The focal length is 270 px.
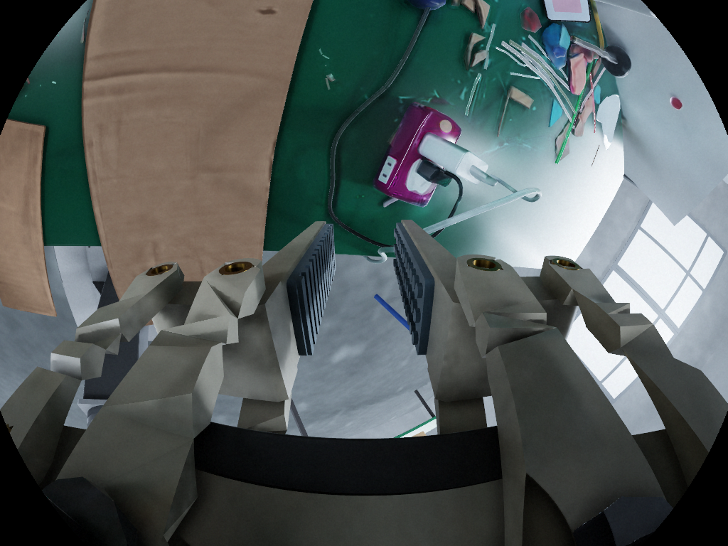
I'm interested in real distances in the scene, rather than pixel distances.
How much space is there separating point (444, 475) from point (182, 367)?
2.3cm

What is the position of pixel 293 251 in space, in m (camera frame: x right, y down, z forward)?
(-0.018, -0.005, 0.066)

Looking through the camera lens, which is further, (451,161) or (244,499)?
(451,161)

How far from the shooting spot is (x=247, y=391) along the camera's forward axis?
0.046 meters

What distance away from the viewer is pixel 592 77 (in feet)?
1.052

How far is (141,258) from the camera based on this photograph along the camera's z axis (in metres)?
0.197

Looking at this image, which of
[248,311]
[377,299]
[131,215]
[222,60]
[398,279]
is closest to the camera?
[248,311]

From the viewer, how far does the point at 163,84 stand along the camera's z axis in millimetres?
123

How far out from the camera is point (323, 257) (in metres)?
0.077

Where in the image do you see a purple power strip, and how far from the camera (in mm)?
(411, 180), 265 mm

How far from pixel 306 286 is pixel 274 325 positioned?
15 mm

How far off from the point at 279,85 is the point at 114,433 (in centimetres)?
23.0

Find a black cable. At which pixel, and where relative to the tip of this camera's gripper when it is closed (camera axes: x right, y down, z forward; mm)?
[330, 210], offset (-35, -57, 176)

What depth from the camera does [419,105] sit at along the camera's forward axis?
23.1cm

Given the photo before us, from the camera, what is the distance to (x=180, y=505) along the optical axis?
0.030 feet

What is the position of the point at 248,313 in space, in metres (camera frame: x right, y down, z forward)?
(-0.016, 0.006, 0.034)

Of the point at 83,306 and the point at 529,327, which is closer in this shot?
the point at 529,327

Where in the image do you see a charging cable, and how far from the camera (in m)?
[505,200], 0.179 m

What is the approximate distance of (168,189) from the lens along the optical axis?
179mm

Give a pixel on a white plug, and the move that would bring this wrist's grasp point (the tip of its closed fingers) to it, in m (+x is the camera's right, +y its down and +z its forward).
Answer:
(476, 173), offset (0.098, -0.077, 0.105)
